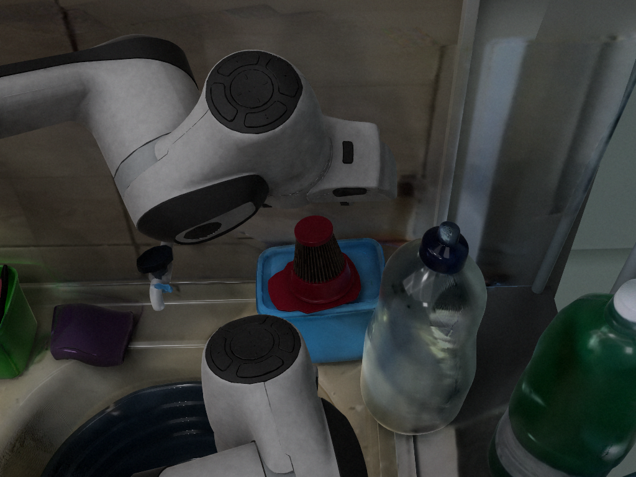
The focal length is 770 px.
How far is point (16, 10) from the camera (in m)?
0.791
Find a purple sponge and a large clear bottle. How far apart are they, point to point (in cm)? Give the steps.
Purple sponge: pixel (103, 347), depth ≈ 108.0 cm
Large clear bottle: pixel (421, 355), depth ≈ 85.6 cm
Difference in the image plane ≈ 41.9 cm
Depth difference = 108.0 - 85.6 = 22.4 cm
Straight-line distance = sqrt(difference in the image plane^2 + depth difference^2) = sqrt(41.9^2 + 22.4^2) = 47.5 cm
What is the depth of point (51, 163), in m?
0.950
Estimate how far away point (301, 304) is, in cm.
97.3
